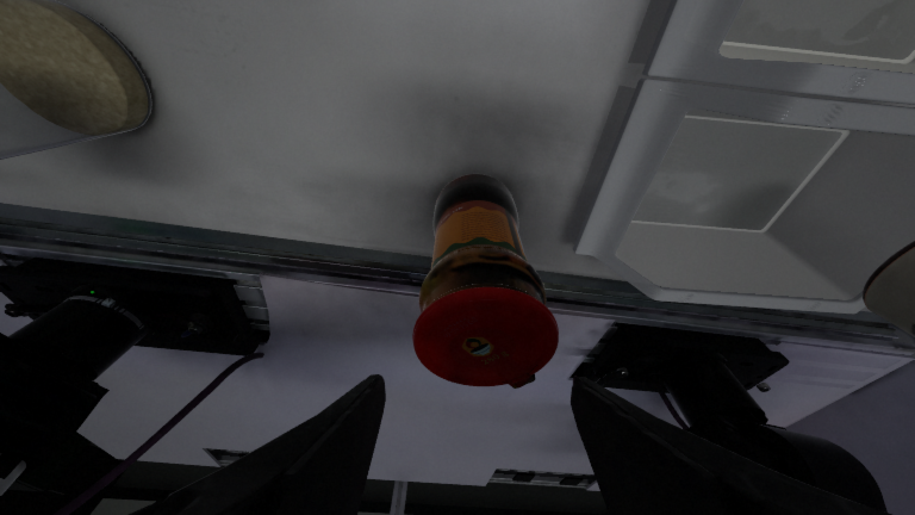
<question>How far is the point at (591, 359) from the end of the gripper fingers? Roughly is fine.</question>
<answer>About 0.30 metres from the point at (591, 359).</answer>
<question>how far do the fingers have to go forward to get to the red capped condiment bottle located at (495, 244)
Roughly is fine.</question>
<answer>About 0.05 metres.</answer>
<question>Is the arm lined up on the red capped condiment bottle located at (495, 244), give or take 0.01 metres? Return a boolean.</question>
<answer>False</answer>
<question>What about the point at (733, 314), within 0.2 metres of the jaw tips? Return a boolean.</question>
<answer>False</answer>
